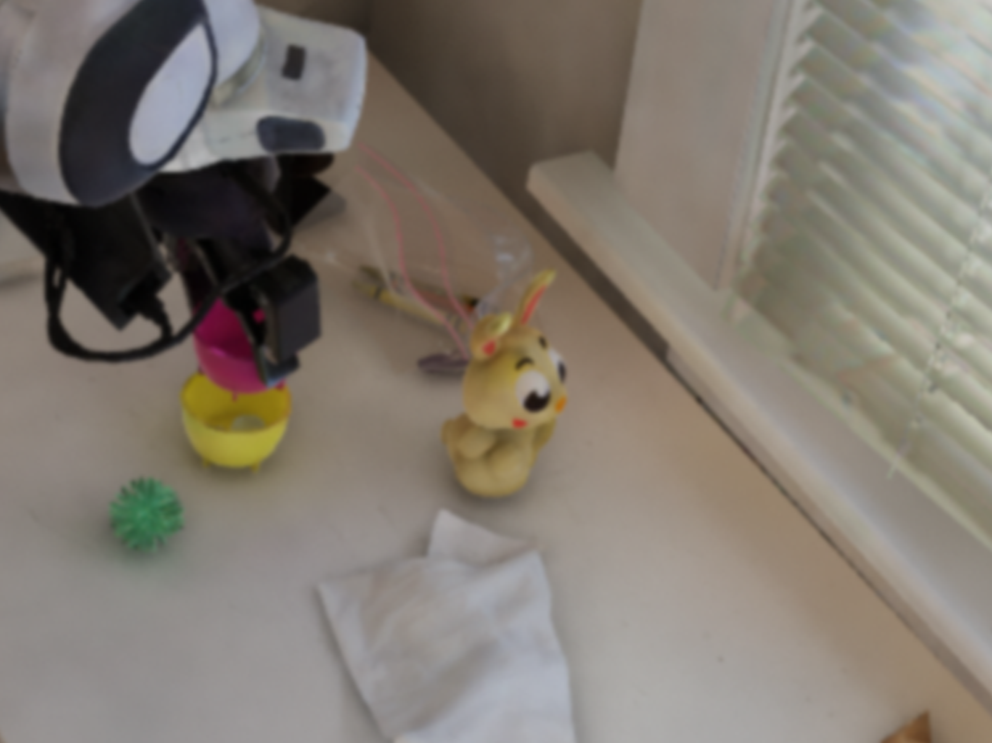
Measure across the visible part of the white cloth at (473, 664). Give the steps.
Actual size ≈ 10.1 cm
Endpoints: (356, 682), (560, 651)
Apparent size = √((560 - 356)² + (682 - 651)²) = 206 px
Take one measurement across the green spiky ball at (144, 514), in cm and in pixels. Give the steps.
Actual size ≈ 3.4 cm
Endpoints: (123, 536), (170, 489)
Apparent size = √((170 - 123)² + (536 - 489)²) = 66 px
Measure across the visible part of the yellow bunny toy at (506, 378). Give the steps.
Actual size ≈ 5.4 cm
Endpoints: (468, 366), (565, 397)
Apparent size = √((565 - 468)² + (397 - 366)²) = 102 px
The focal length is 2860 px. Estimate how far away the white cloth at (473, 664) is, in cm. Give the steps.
Depth = focal length · actual size / apparent size = 2860 · 10.1 / 206 = 140.2 cm
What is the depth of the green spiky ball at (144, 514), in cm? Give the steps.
Depth = focal length · actual size / apparent size = 2860 · 3.4 / 66 = 147.3 cm
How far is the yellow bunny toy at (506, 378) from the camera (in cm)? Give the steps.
Depth = focal length · actual size / apparent size = 2860 · 5.4 / 102 = 151.4 cm
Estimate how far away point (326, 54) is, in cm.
134.2
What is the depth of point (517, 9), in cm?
170.3
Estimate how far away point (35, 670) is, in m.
1.401
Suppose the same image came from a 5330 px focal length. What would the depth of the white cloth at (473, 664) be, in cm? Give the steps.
Depth = focal length · actual size / apparent size = 5330 · 10.1 / 206 = 261.3 cm
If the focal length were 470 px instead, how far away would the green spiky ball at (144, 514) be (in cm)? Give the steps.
Depth = focal length · actual size / apparent size = 470 · 3.4 / 66 = 24.2 cm
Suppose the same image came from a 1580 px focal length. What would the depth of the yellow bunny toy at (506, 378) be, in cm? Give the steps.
Depth = focal length · actual size / apparent size = 1580 · 5.4 / 102 = 83.6 cm
